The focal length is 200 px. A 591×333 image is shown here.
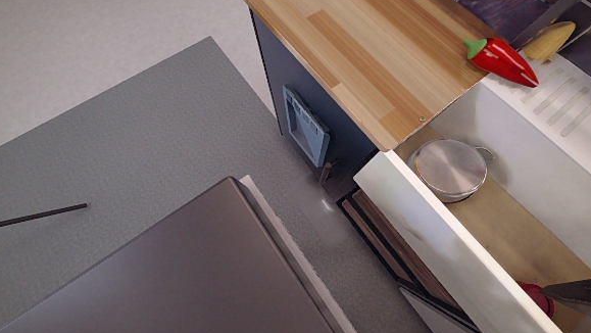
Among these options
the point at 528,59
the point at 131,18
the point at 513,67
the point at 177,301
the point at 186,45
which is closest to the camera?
the point at 177,301

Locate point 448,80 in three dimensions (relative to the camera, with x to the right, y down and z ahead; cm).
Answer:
(19.7, -10.9, 24.8)

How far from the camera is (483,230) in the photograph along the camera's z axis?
0.920 ft

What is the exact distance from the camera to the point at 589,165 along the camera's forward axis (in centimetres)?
20.7

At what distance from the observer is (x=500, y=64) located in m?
0.229

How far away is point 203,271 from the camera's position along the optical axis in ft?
0.489

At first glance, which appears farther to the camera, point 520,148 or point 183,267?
point 520,148

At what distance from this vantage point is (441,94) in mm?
243

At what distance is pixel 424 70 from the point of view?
25.4 centimetres

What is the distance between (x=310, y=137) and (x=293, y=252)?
27.0 centimetres

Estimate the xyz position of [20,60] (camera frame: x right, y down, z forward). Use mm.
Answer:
(-1264, -485, 1000)

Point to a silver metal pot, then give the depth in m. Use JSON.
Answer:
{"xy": [461, 179], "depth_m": 0.260}

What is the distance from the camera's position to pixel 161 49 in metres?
0.985

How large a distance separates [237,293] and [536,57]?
44.0 cm

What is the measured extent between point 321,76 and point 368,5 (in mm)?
144

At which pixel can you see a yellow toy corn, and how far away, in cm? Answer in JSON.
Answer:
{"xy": [541, 42], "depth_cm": 24.0}

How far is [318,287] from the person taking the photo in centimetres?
18.6

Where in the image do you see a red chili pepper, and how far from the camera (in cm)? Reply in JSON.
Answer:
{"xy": [495, 58], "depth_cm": 22.9}

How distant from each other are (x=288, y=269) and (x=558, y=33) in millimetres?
406
